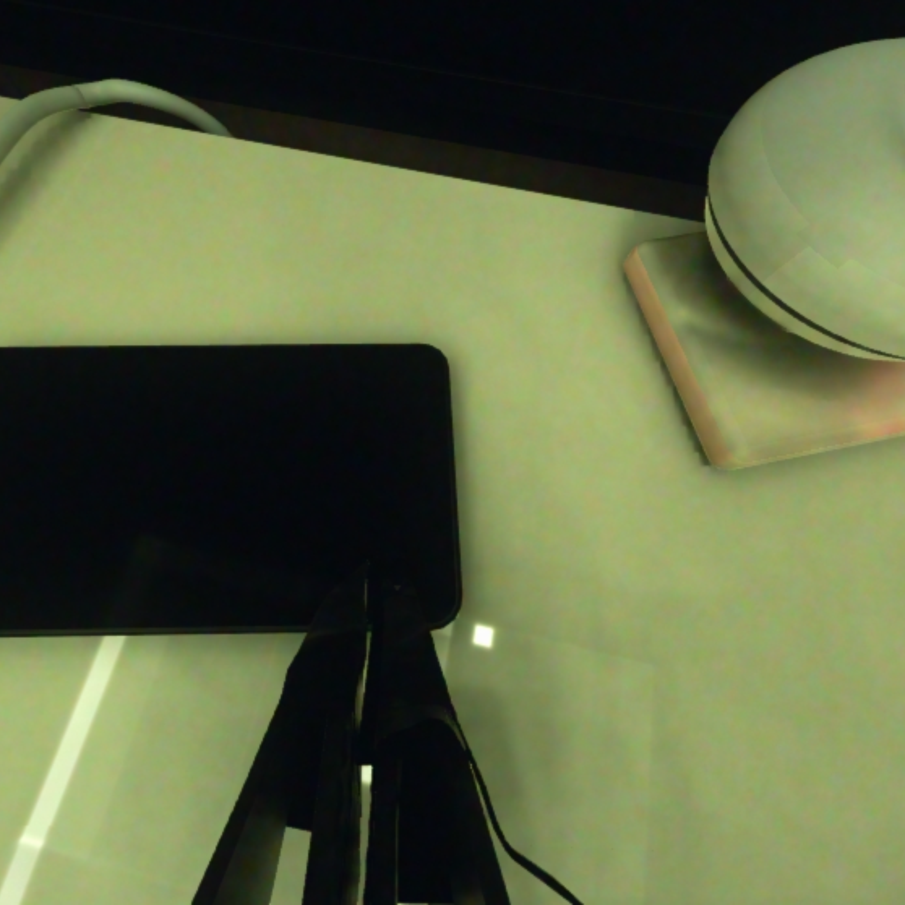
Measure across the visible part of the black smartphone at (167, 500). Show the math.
True size ≈ 8.6 cm
Edges: (165, 345), (170, 635)
Size in pixels = sqrt((170 - 165)^2 + (635 - 345)^2) = 290 px
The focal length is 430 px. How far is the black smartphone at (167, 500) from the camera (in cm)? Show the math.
Depth = focal length * true size / size in pixels = 430 * 8.6 / 290 = 12.8 cm
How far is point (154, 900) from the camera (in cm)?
10.0
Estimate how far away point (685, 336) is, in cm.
13.4
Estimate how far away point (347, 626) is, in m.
0.071
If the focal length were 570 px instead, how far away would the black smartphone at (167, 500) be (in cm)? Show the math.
Depth = focal length * true size / size in pixels = 570 * 8.6 / 290 = 16.9 cm
